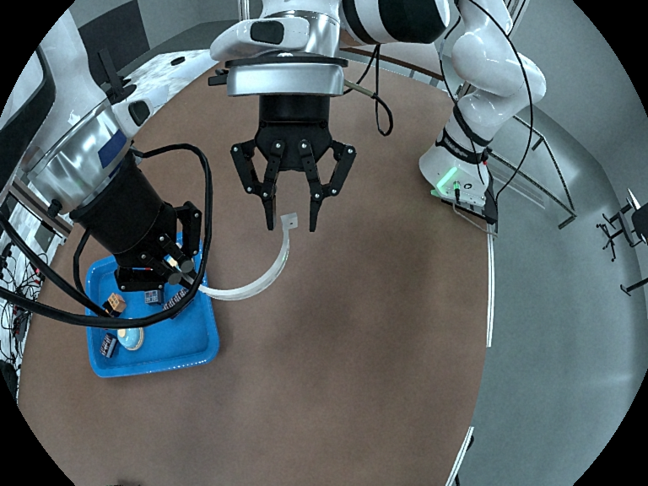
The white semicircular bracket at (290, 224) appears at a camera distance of 0.331 m.
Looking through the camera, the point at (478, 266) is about 0.503 m away.
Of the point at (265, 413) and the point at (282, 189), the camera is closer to the point at (265, 413).
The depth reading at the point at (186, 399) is 0.329 m.
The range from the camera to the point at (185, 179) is 0.534 m.
